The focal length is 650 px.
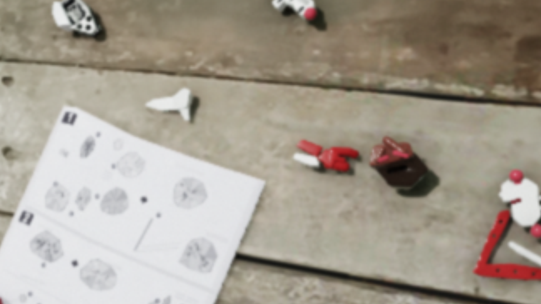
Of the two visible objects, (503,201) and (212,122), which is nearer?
(503,201)

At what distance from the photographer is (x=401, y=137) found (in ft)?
1.105

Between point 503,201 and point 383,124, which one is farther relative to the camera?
point 383,124

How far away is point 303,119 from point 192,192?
7.1 cm

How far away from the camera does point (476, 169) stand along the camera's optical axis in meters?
0.327

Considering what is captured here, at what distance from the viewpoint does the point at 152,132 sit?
0.365 m

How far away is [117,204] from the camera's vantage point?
35.7cm

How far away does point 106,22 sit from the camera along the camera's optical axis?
386 mm

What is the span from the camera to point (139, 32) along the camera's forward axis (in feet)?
1.247

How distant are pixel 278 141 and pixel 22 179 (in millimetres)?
157

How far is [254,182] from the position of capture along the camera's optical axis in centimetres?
34.4

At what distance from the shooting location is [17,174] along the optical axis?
377mm

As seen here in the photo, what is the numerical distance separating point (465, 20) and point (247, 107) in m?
0.120

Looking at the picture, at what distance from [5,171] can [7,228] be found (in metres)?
0.035

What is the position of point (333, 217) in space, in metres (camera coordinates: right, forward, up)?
(0.031, 0.335, -0.034)

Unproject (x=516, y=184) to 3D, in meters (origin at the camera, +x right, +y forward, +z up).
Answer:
(0.113, 0.314, -0.015)
